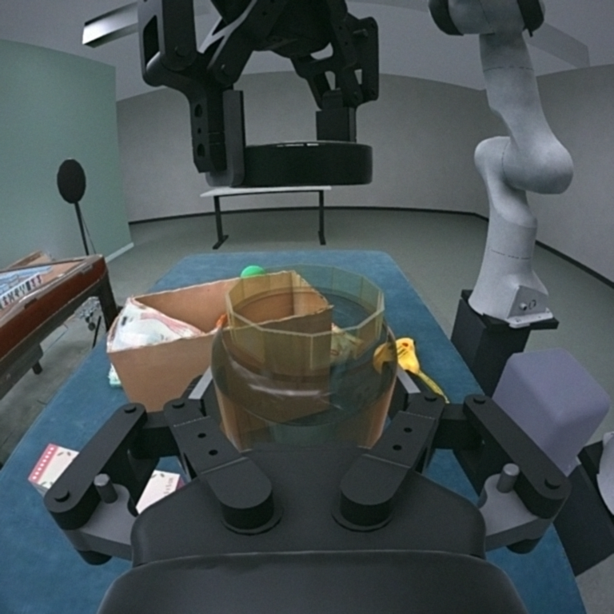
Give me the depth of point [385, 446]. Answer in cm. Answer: 7 cm.
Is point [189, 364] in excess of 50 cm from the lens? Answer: No.
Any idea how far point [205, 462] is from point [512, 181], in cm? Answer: 66 cm.
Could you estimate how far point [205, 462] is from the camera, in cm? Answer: 7 cm.
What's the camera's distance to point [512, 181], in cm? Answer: 48 cm.
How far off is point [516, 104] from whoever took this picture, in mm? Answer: 380 mm.
